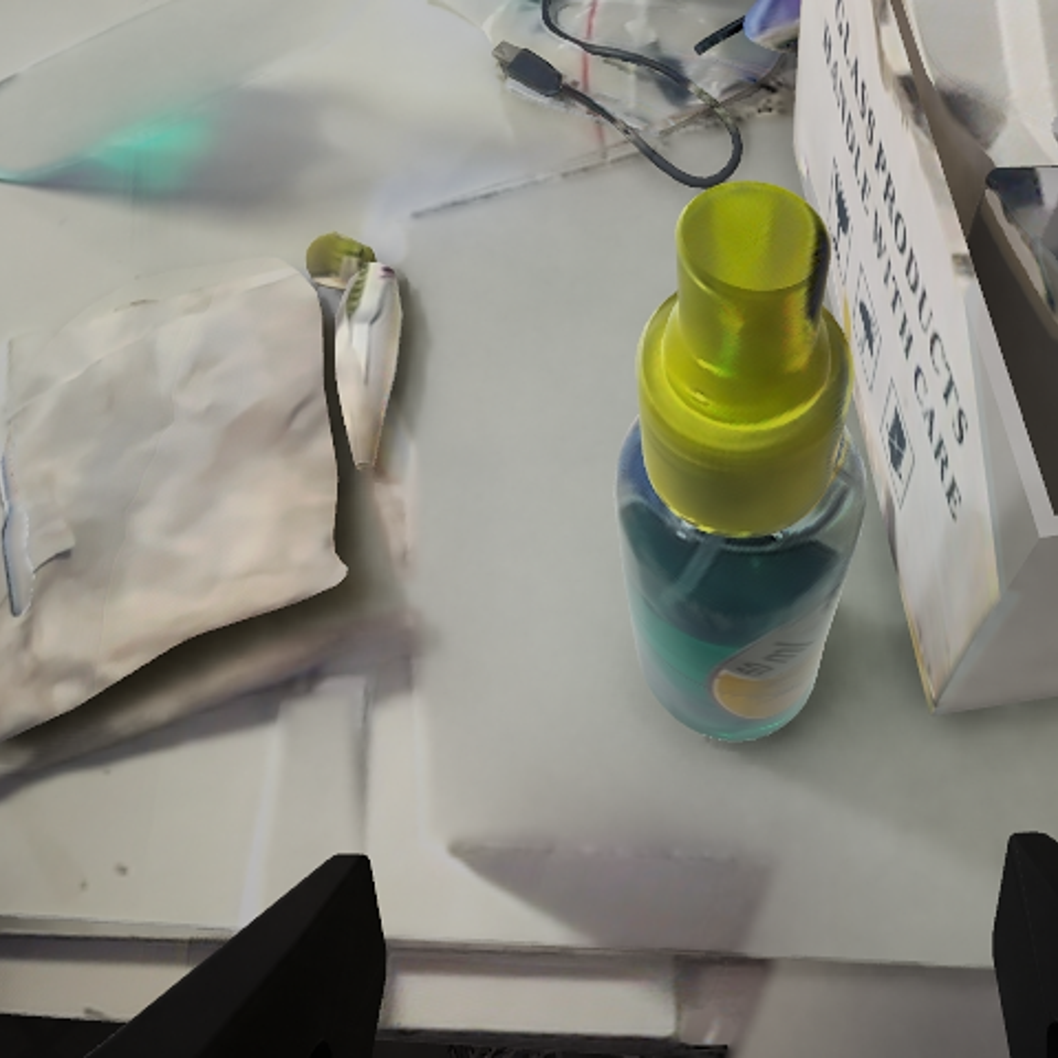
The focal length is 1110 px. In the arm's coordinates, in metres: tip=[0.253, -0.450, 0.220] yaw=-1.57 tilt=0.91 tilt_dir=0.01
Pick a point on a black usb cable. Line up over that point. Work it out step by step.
Black usb cable: at (521, 65)
Where the gripper would land: (692, 978)
Gap right in the image ~ -0.052 m
Gap up in the image ~ 0.249 m
Image right, in the arm's axes = (cos(yaw), sin(yaw)) = (cos(-1.57), sin(-1.57)) = (0.001, -1.000)
Image up, in the arm's axes = (-sin(yaw), cos(yaw)) = (1.000, 0.001)
Move = gap right * image right + gap up * image up = -0.052 * (0.001, -1.000) + 0.249 * (1.000, 0.001) = (0.249, 0.052) m
Goal = tip + move = (0.253, -0.450) + (0.249, 0.052) = (0.502, -0.398) m
Distance to move = sqrt(0.249**2 + 0.052**2) = 0.254 m
Already lined up (within 0.02 m)? 0.254 >= 0.02, so no
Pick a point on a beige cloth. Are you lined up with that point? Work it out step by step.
Beige cloth: at (155, 408)
Where the gripper would land: (692, 978)
Gap right in the image ~ -0.136 m
Gap up in the image ~ 0.132 m
Image right, in the arm's axes = (cos(yaw), sin(yaw)) = (cos(-1.57), sin(-1.57)) = (0.001, -1.000)
Image up, in the arm's axes = (-sin(yaw), cos(yaw)) = (1.000, 0.001)
Move = gap right * image right + gap up * image up = -0.136 * (0.001, -1.000) + 0.132 * (1.000, 0.001) = (0.132, 0.136) m
Goal = tip + move = (0.253, -0.450) + (0.132, 0.136) = (0.385, -0.314) m
Distance to move = sqrt(0.132**2 + 0.136**2) = 0.190 m
Lined up (within 0.02 m)? 0.190 >= 0.02, so no
